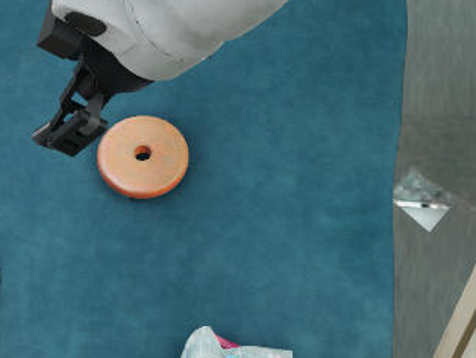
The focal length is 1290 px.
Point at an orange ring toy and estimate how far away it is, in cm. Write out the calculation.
Location: (129, 172)
Edge pixels: (97, 157), (187, 157)
Size in the image = 187 - 97 = 90 px
Physical size ≈ 8.7 cm
Depth = focal length · physical size / size in the image = 1290 · 8.7 / 90 = 124.7 cm
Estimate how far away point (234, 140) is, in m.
1.268
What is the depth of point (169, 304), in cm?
118.6
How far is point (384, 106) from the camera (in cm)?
128.4
